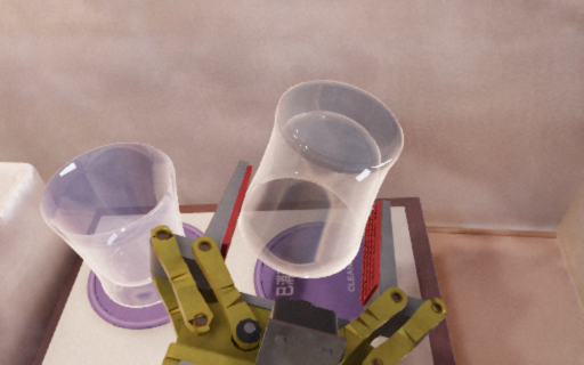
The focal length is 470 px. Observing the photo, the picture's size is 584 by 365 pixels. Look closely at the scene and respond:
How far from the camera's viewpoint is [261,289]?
0.31m

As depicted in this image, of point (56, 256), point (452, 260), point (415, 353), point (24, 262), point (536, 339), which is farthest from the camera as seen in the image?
point (452, 260)

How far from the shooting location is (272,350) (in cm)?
16.0

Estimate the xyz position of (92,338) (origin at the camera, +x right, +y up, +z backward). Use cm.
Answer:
(-12.6, -9.8, -29.9)

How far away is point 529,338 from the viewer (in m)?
0.38

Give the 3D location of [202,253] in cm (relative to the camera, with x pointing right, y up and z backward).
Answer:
(-4.0, -3.2, -21.1)

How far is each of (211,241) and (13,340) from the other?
0.18 m

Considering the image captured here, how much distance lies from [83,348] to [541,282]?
1.209 feet

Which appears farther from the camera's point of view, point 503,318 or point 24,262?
point 503,318

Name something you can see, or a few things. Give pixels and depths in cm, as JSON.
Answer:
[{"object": "clear glass", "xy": [318, 186], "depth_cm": 21.5}]

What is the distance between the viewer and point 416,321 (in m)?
0.21

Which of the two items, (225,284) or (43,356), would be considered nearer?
(225,284)

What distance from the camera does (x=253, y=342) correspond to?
18.8cm

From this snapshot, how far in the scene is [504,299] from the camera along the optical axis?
1.330 feet

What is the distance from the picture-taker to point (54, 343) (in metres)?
0.30

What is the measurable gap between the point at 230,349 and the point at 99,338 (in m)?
0.15

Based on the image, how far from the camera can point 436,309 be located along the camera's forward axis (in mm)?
219

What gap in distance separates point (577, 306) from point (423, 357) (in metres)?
0.20
